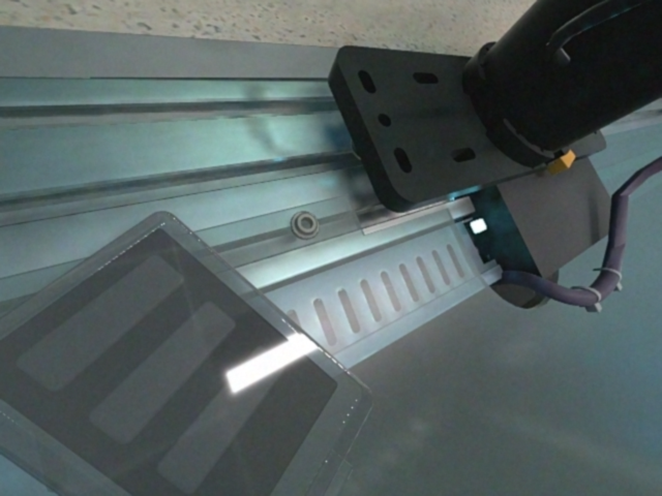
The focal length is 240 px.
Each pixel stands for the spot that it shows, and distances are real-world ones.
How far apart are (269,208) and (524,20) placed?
0.131 meters

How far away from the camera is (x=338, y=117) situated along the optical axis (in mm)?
121

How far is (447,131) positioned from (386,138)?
3.5cm

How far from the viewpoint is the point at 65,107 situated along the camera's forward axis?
8.1 centimetres

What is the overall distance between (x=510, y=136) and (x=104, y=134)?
16.1 centimetres

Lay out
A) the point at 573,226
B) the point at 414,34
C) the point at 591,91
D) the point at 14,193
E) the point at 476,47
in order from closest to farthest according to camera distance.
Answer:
1. the point at 14,193
2. the point at 591,91
3. the point at 573,226
4. the point at 414,34
5. the point at 476,47

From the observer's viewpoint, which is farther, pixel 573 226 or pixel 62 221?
pixel 573 226

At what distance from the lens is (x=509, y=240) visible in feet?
0.424

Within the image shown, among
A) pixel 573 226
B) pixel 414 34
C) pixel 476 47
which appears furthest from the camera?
pixel 476 47

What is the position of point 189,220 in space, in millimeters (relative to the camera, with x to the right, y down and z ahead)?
(-49, -9, 84)

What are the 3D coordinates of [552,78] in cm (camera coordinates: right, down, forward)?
(8.5, -6.6, 9.3)

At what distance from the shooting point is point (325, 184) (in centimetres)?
10.8

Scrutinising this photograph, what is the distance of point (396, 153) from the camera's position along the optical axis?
9.6 centimetres

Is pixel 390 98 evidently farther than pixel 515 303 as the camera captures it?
No

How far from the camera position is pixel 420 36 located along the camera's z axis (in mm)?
168

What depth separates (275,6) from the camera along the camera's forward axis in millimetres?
125

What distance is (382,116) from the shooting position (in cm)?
9.5

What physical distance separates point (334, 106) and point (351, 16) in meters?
0.065

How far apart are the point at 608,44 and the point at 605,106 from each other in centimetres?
2.2

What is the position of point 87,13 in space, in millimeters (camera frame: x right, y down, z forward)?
(-90, -87, 90)

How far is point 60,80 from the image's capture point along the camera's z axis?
80 mm
